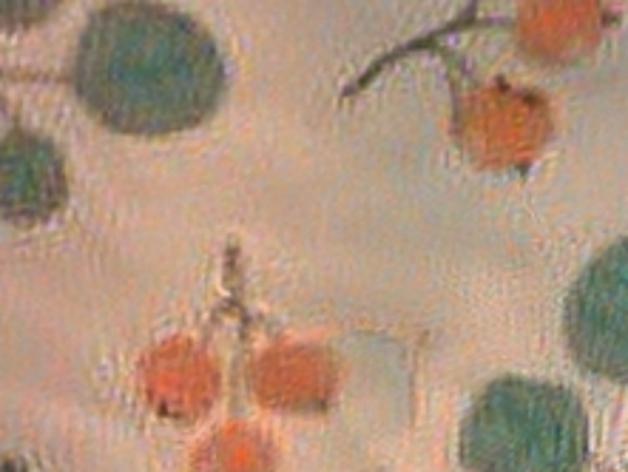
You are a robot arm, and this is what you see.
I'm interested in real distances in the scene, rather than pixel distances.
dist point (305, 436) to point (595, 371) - 2.8 inches
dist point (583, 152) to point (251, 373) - 3.7 inches
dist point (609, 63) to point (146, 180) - 4.3 inches
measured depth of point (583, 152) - 8.1 inches
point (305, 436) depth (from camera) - 8.7 inches
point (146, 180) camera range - 8.8 inches
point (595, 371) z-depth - 8.1 inches
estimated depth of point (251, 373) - 8.8 inches
